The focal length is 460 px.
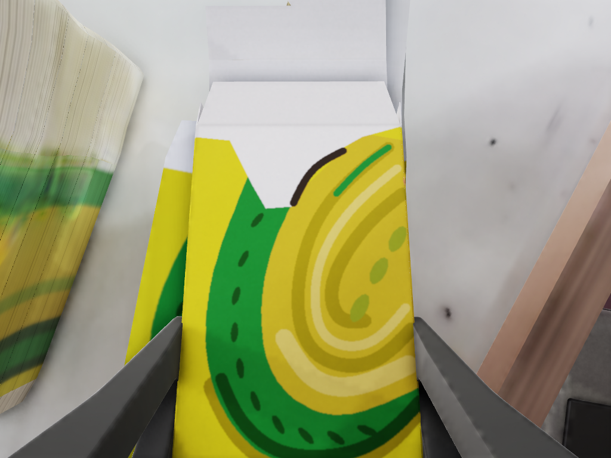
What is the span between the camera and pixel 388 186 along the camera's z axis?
117 millimetres

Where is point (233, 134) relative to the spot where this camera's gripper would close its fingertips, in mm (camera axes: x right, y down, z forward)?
(-17, -52, 4)

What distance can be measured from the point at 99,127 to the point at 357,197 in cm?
14.3

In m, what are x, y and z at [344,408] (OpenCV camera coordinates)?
(0.009, 0.040, 0.103)

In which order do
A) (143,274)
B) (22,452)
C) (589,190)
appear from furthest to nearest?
(589,190)
(143,274)
(22,452)

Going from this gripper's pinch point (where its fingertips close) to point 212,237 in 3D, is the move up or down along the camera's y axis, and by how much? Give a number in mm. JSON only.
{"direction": "up", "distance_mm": 25}

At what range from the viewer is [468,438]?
75mm

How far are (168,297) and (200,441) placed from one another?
0.041 m

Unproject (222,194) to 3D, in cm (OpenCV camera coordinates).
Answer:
(-2.1, -0.9, 11.7)

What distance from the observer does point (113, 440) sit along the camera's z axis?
0.073 m

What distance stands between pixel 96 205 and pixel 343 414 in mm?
170

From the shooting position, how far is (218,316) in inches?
4.27

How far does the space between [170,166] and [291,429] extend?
83 mm

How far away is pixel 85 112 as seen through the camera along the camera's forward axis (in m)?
0.190

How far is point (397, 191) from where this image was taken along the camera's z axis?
117 mm

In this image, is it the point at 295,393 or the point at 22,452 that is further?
the point at 295,393

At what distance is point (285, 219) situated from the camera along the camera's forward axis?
4.53 inches

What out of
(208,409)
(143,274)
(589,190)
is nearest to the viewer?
(208,409)

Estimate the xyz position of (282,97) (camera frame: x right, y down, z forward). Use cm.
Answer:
(-0.6, -3.6, 12.3)

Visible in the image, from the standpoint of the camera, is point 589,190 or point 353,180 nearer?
point 353,180

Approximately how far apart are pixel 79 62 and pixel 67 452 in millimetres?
153

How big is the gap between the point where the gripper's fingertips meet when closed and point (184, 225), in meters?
0.047

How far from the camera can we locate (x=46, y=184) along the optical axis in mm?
175

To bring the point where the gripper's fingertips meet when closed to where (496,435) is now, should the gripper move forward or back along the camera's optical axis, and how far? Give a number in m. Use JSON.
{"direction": "back", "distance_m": 0.047}

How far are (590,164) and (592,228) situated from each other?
4.6 centimetres

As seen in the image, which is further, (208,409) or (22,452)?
(208,409)

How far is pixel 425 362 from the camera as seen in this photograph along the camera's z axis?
0.318 feet
